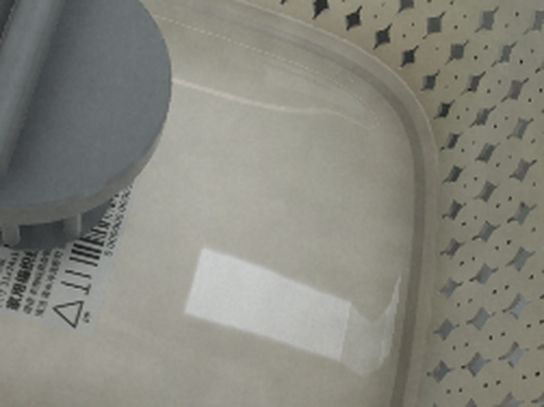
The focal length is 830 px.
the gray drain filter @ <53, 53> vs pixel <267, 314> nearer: The gray drain filter @ <53, 53>
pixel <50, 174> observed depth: 17.4 cm
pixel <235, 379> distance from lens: 23.1 cm
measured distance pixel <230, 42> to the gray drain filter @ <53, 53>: 10.0 cm
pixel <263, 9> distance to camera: 27.5 cm
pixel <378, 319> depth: 25.1 cm
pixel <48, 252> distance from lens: 23.1 cm
